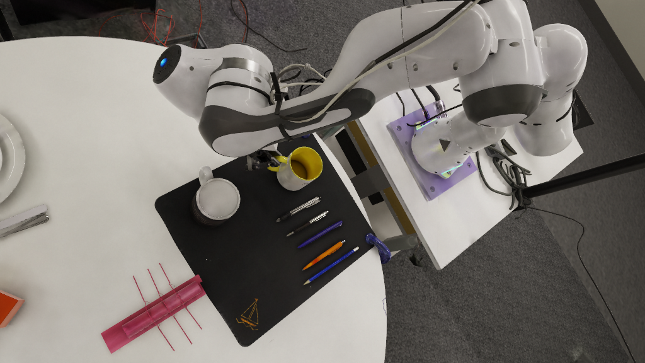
1. Can you tell how far the point at (424, 194) is from the camera (centimetres)? No need to be exact. Answer in a sentence.
It's 111 cm away.
2. Can you tell how far the black mat located at (240, 263) is from the camera (centimetres)? No need to be exact. Answer in a sentence.
It's 86 cm away.
3. Can you tell how far the blue clamp located at (383, 254) is from the camera (centimetres)? No need to be exact. Answer in a sentence.
It's 102 cm away.
4. Can you tell how far the white cup located at (294, 174) is from the camera (centimetres)? No need to be exact. Answer in a sentence.
It's 86 cm away.
5. Can you tell how far the point at (24, 93) is from the camera (centimetres)? No need to be exact. Answer in a sentence.
It's 77 cm away.
6. Can you tell how far the point at (33, 154) is from the camera (centimetres)? No need to be exact. Answer in a sentence.
It's 75 cm away.
7. Which is closer: the point at (290, 247), the point at (58, 251)? Tell me briefly.
The point at (58, 251), it seems.
